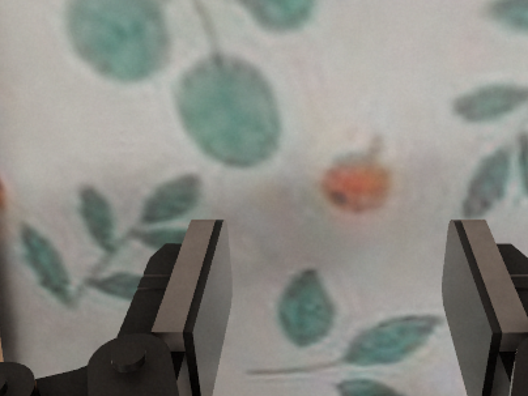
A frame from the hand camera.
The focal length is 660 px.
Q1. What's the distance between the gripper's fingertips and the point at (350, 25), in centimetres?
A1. Around 7.7 centimetres

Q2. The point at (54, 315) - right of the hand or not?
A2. No

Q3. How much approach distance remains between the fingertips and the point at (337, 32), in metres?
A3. Around 0.070 metres

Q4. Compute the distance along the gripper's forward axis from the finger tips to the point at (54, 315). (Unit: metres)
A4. Around 0.074 metres

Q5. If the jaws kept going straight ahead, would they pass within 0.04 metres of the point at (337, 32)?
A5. Yes

